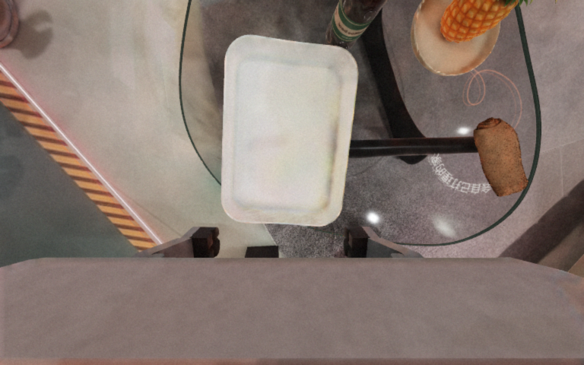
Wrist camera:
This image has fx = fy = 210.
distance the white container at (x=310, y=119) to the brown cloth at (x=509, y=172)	19.4 inches
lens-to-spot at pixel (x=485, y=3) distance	14.3 inches
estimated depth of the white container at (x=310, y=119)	18.8 inches
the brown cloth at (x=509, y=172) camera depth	19.6 inches
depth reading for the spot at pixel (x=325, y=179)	19.9 inches
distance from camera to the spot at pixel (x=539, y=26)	33.9 inches
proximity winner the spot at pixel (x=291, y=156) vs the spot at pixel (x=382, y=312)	the spot at pixel (x=382, y=312)
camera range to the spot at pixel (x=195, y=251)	4.4 inches
